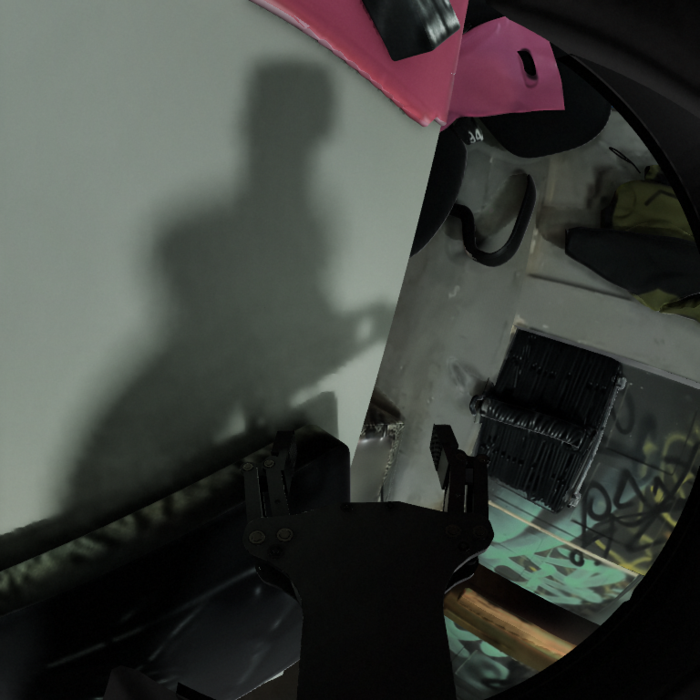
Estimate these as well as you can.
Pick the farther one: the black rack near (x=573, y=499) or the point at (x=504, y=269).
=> The point at (x=504, y=269).
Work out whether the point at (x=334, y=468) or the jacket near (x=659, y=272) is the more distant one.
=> The jacket near (x=659, y=272).
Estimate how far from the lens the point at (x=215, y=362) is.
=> About 15.8 centimetres.
